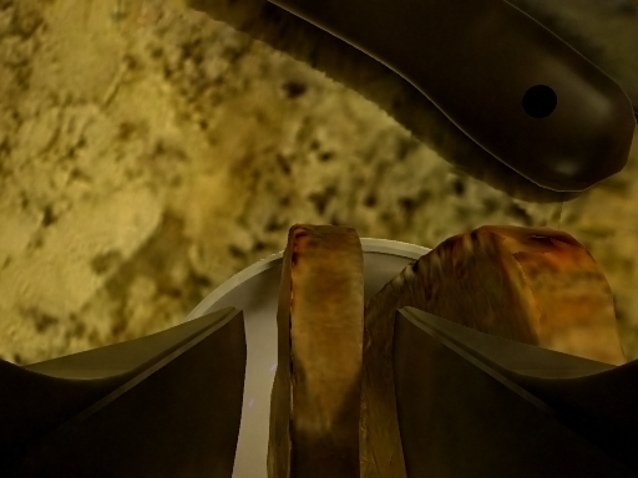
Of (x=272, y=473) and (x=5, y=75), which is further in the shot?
(x=5, y=75)

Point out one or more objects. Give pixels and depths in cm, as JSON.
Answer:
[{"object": "dark brown spoon", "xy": [455, 59], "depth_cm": 19.5}]

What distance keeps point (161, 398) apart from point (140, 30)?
219mm

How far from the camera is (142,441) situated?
0.062 meters

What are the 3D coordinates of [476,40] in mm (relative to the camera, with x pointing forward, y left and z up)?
(194, -41, 51)

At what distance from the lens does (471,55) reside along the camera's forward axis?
19.4 cm

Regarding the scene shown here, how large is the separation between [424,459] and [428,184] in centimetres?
12.7

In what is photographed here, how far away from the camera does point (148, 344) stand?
78 millimetres

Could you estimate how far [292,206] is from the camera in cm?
22.9

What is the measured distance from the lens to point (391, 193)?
0.218 meters

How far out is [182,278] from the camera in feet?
0.787

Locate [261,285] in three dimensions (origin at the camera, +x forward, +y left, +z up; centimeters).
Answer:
(17.0, 1.3, -1.1)

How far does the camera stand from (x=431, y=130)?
217 millimetres

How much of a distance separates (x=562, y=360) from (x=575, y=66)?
0.139m

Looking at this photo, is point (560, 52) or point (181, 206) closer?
point (560, 52)

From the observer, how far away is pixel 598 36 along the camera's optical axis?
19.9 cm

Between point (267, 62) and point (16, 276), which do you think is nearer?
point (267, 62)
